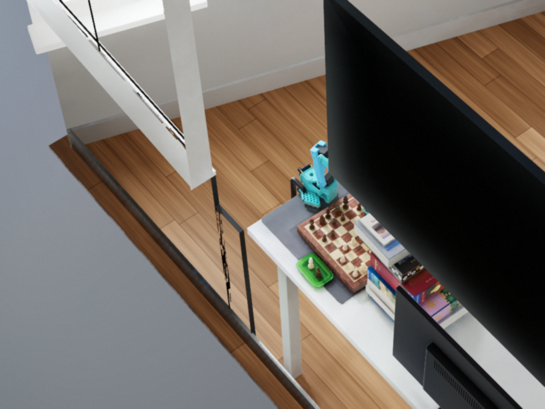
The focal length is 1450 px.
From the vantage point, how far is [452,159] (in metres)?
3.043

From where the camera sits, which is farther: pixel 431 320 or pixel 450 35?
pixel 450 35

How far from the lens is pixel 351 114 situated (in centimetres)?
334.0

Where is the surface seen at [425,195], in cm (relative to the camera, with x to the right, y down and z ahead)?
(34.1, -2.0, 324.4)

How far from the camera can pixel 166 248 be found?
524.5 cm

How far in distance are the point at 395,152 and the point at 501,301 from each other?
406mm

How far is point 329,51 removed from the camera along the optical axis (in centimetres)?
325.3

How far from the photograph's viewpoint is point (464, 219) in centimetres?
314.5

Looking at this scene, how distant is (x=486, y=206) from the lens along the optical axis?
3.033 m

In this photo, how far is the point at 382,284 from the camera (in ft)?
13.507

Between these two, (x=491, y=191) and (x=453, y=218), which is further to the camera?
(x=453, y=218)

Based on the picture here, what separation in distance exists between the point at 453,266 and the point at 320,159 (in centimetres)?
103.3

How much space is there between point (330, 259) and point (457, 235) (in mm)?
1140

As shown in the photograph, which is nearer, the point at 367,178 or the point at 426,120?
the point at 426,120

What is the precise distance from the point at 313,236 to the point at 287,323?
0.419 meters

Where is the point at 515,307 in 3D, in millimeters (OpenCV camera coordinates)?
(530, 224, 3164)

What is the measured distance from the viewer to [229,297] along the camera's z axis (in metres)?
4.970

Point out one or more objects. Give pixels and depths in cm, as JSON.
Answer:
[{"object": "thick grey book", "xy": [390, 250], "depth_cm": 398.4}, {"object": "green tray", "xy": [324, 272], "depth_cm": 432.6}]
